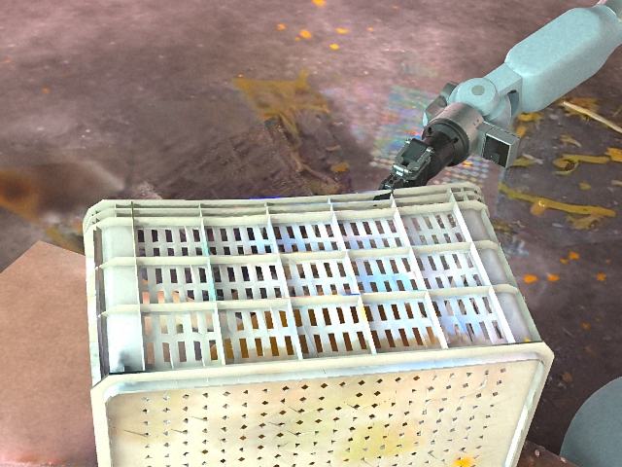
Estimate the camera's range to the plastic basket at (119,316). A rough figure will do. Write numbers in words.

one hundred ten centimetres

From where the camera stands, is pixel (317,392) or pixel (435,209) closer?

pixel (317,392)

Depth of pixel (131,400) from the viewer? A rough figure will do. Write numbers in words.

one hundred seven centimetres

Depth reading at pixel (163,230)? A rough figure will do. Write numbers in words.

one hundred twenty-two centimetres

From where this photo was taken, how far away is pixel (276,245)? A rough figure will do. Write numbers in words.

one hundred twenty centimetres

